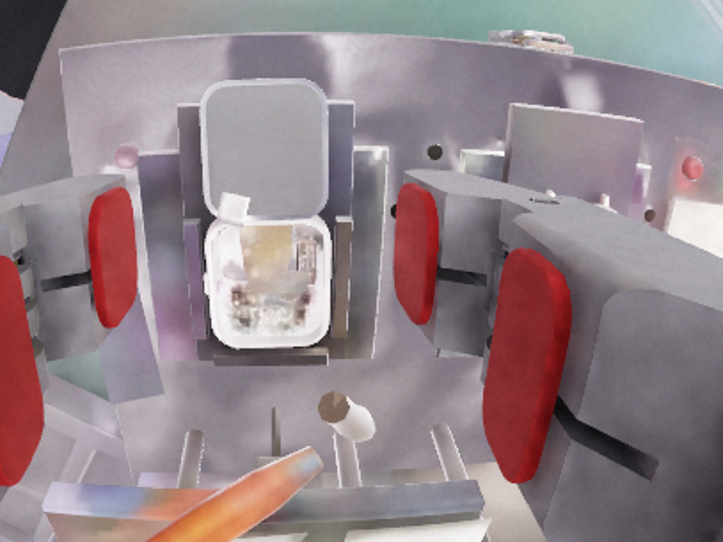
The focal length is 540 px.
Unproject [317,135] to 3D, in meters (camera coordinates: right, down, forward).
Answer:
(-0.012, -0.037, 0.147)

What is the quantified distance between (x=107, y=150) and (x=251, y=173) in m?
0.049

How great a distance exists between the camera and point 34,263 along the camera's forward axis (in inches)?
3.68

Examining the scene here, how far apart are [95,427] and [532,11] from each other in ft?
1.037

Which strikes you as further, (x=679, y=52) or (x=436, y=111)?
(x=679, y=52)

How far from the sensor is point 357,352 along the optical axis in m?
0.194

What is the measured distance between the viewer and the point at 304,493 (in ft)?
0.339

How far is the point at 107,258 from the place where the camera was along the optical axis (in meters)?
0.108

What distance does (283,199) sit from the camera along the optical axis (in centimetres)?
15.1

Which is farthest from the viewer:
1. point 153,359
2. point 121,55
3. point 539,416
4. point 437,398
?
point 437,398

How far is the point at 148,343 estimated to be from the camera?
182 mm

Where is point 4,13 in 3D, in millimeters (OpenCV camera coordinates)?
(-481, -376, 583)

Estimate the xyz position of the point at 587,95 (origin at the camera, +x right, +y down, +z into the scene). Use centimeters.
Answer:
(7.8, -5.9, 16.8)

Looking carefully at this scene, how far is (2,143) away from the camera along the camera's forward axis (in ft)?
2.213

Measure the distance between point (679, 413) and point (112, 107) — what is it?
15.9 cm

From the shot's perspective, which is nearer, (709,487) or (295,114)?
(709,487)

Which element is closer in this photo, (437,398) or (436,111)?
(436,111)

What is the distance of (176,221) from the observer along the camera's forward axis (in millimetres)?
163

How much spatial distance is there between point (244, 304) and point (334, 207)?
0.136ft

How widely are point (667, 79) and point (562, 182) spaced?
2.37 inches

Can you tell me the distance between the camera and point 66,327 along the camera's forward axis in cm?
10.1

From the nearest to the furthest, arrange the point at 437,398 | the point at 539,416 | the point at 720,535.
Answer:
1. the point at 720,535
2. the point at 539,416
3. the point at 437,398

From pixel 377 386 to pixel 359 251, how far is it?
5.8 centimetres
